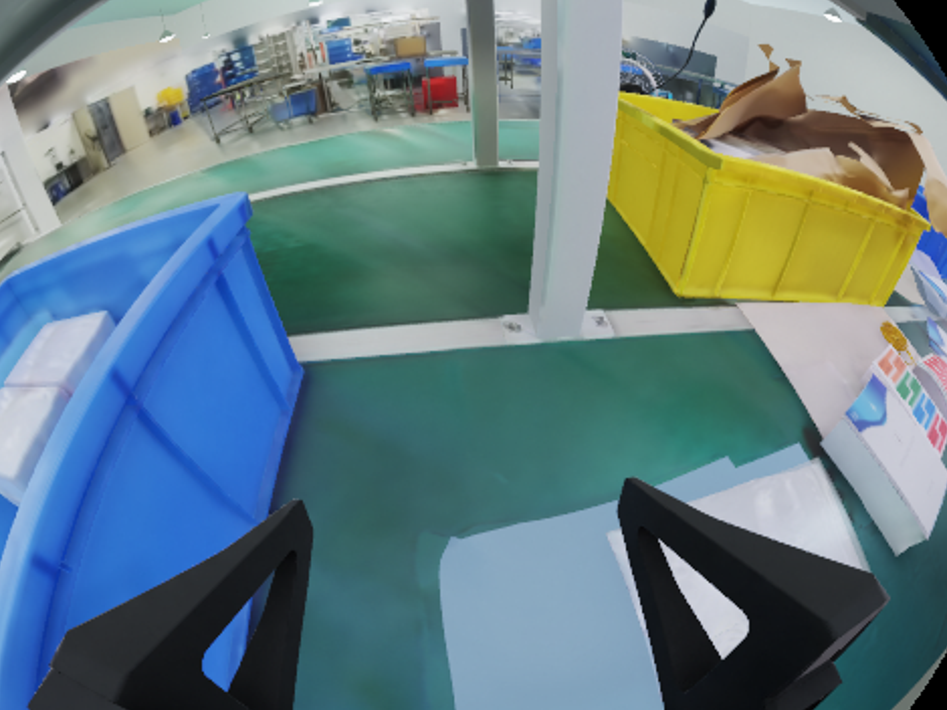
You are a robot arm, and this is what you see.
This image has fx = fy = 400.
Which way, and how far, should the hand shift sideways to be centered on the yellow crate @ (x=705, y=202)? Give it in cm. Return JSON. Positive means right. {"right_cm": 24.7}
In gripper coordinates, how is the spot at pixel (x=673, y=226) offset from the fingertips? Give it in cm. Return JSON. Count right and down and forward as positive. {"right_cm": 25.4, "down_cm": -6.2, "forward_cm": 32.2}
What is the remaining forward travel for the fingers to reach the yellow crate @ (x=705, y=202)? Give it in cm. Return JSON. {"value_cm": 25.6}
